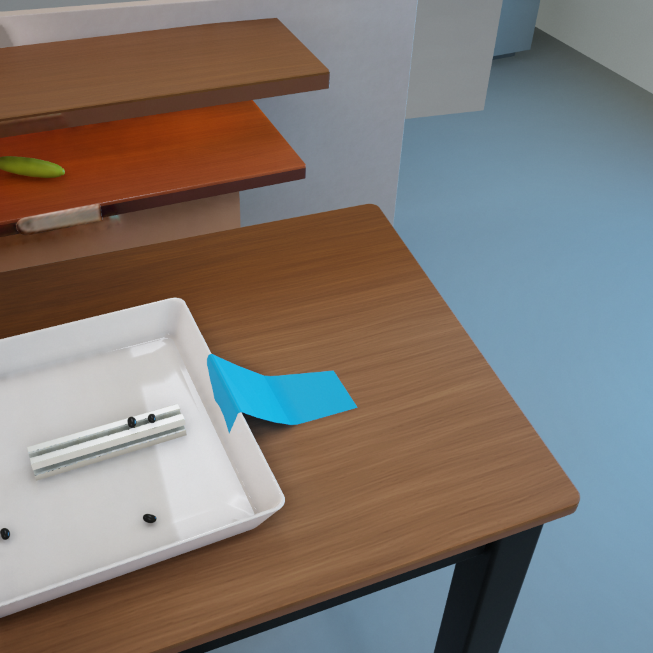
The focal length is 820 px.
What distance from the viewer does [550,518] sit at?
639mm

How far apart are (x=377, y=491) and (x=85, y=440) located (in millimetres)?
235

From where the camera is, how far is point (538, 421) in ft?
5.626

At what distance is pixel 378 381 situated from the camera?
738mm

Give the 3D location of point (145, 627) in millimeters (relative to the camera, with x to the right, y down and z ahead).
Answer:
(-122, 203, 550)

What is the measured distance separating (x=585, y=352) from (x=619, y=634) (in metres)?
0.705

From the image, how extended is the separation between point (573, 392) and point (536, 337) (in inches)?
7.35

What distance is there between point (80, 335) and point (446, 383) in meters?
0.334

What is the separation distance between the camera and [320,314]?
806 mm

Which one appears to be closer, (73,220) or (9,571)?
(9,571)

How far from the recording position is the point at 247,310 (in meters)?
0.807

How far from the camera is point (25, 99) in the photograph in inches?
46.47

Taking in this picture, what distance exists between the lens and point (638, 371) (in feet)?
6.044

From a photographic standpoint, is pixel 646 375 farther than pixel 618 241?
No

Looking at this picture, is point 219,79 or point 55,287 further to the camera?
point 219,79

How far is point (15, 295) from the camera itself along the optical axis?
2.661 ft

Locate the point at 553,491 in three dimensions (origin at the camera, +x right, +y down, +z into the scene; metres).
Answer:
(0.181, 0.131, 0.651)
